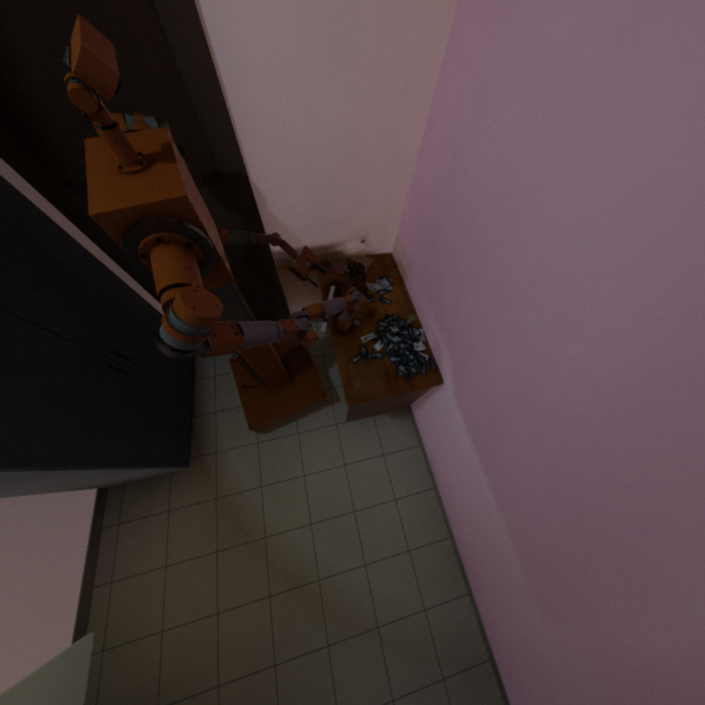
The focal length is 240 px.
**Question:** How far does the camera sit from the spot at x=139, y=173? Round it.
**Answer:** about 0.5 metres

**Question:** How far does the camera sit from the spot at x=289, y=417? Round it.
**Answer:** about 1.8 metres

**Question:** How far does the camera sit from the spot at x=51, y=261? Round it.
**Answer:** about 1.0 metres

